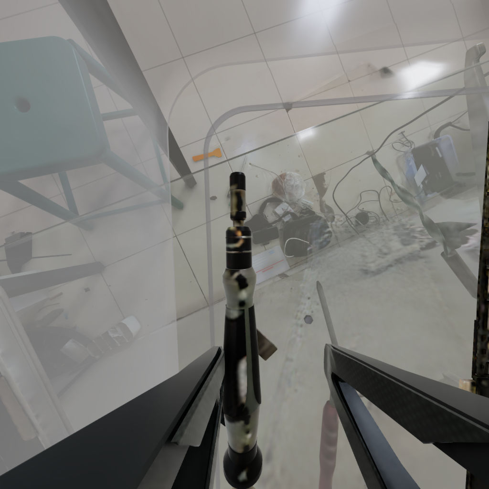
wrist cam: point (482, 249) above or below the jaws' center line, how far Answer: up: 0.051 m
Does point (482, 249) lie left or right of the jaws? Answer: right
Compute the distance from the fingertips to point (483, 201). Answer: 0.122 m
Lateral offset, tool tip to point (244, 186)? Answer: left: 0.014 m
What's the depth of point (244, 186) in this frame? Answer: 0.085 m
What distance along the pointing axis separates the jaws from point (482, 249)? Answer: 0.005 m
